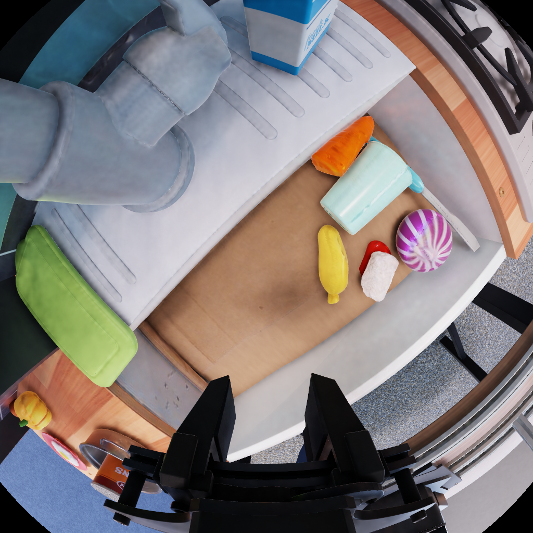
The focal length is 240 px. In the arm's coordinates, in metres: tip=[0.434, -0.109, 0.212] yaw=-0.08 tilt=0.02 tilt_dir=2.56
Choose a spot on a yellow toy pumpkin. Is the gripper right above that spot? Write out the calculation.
Yellow toy pumpkin: pixel (39, 404)
Where the gripper would land: (270, 295)
Error right in the image ≈ -0.281 m
Error up in the image ≈ -0.121 m
Image right, in the arm's axes = (cos(yaw), sin(yaw)) = (cos(-0.08), sin(-0.08)) = (0.997, -0.080)
Image up, in the arm's axes = (-sin(yaw), cos(yaw)) = (0.080, 0.997)
Move = error right * image right + error up * image up = -0.281 * (0.997, -0.080) + (-0.121) * (0.080, 0.997) = (-0.290, -0.098) m
Goal = tip + move = (0.434, -0.109) + (-0.290, -0.098) = (0.144, -0.207) m
Length of the move = sqrt((-0.290)^2 + (-0.098)^2) = 0.306 m
Lined up (within 0.02 m)? 0.306 >= 0.02, so no
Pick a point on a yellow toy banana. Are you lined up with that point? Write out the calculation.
Yellow toy banana: pixel (330, 259)
Where the gripper would land: (270, 295)
Error right in the image ≈ 0.047 m
Error up in the image ≈ 0.042 m
Image right, in the arm's axes = (cos(yaw), sin(yaw)) = (cos(-0.08), sin(-0.08)) = (0.997, -0.080)
Image up, in the arm's axes = (-sin(yaw), cos(yaw)) = (0.080, 0.997)
Move = error right * image right + error up * image up = 0.047 * (0.997, -0.080) + 0.042 * (0.080, 0.997) = (0.050, 0.038) m
Goal = tip + move = (0.434, -0.109) + (0.050, 0.038) = (0.484, -0.071) m
Length of the move = sqrt(0.050^2 + 0.038^2) = 0.063 m
Lined up (within 0.02 m)? 0.063 >= 0.02, so no
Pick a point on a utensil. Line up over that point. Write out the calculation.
Utensil: pixel (447, 215)
Where the gripper would land: (270, 295)
Error right in the image ≈ 0.147 m
Error up in the image ≈ 0.085 m
Image right, in the arm's axes = (cos(yaw), sin(yaw)) = (cos(-0.08), sin(-0.08)) = (0.997, -0.080)
Image up, in the arm's axes = (-sin(yaw), cos(yaw)) = (0.080, 0.997)
Move = error right * image right + error up * image up = 0.147 * (0.997, -0.080) + 0.085 * (0.080, 0.997) = (0.153, 0.073) m
Goal = tip + move = (0.434, -0.109) + (0.153, 0.073) = (0.587, -0.036) m
Length of the move = sqrt(0.153^2 + 0.073^2) = 0.170 m
Lined up already (within 0.02 m)? 0.170 >= 0.02, so no
